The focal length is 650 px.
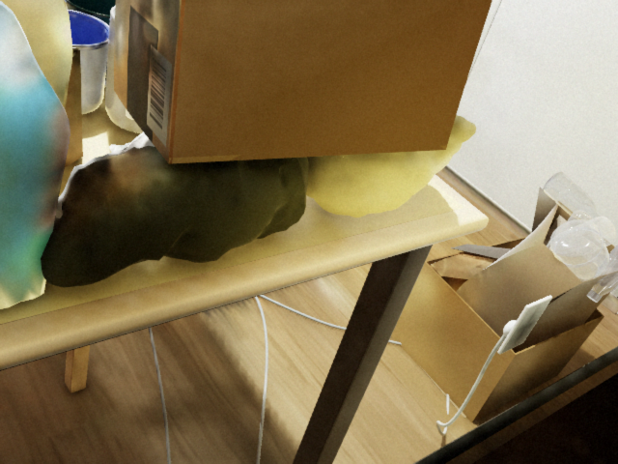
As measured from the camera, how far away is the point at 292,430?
1437 millimetres

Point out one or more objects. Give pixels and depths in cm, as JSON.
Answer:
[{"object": "dark cloth", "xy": [151, 200], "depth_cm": 50.5}]

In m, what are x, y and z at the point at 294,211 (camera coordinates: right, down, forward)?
(-0.014, -0.020, 0.629)

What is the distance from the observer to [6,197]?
44.2cm

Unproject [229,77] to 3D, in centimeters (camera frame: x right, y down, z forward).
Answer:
(-6.1, -11.8, 50.2)

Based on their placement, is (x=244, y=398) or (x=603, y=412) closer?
(x=244, y=398)

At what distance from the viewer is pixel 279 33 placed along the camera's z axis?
1.655 feet

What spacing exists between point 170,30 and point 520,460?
1.439 meters

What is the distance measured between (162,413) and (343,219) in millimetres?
848

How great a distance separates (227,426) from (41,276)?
973mm

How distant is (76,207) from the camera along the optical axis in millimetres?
491

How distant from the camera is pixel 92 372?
1422 mm

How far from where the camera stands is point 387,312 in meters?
0.902

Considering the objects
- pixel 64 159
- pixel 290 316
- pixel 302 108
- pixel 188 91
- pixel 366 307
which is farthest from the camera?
pixel 290 316

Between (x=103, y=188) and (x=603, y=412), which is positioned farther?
(x=603, y=412)

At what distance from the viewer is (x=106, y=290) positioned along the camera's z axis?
0.545m

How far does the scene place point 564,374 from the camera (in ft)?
5.996

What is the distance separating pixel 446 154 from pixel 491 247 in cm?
108.7
